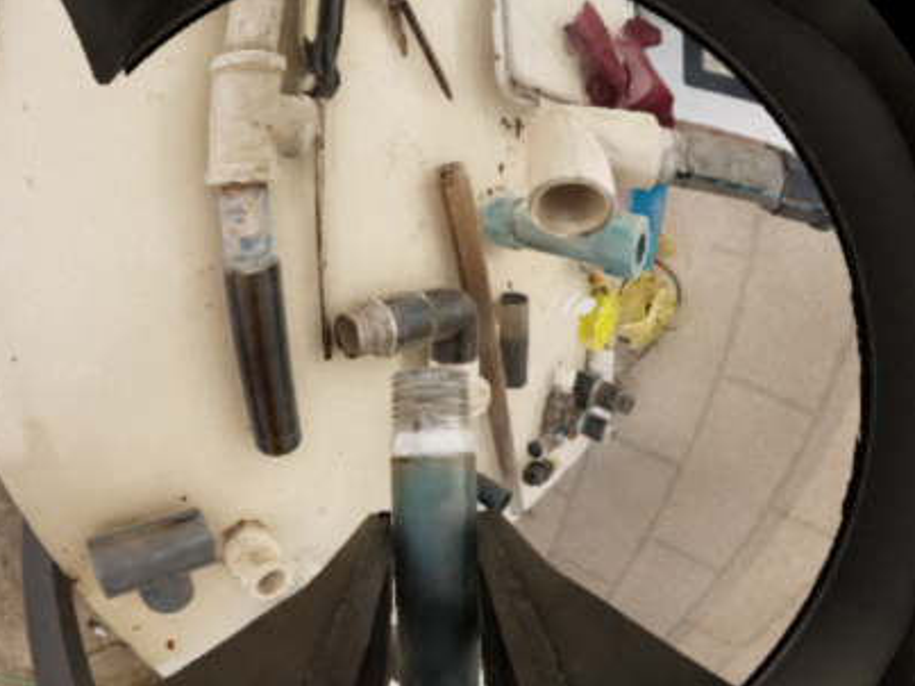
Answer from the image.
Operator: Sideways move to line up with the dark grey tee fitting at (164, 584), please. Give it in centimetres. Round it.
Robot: 13 centimeters left
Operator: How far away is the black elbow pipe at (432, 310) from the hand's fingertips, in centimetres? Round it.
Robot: Approximately 16 centimeters
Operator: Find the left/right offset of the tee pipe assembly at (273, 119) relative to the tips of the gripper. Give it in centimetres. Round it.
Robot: 6 centimeters left
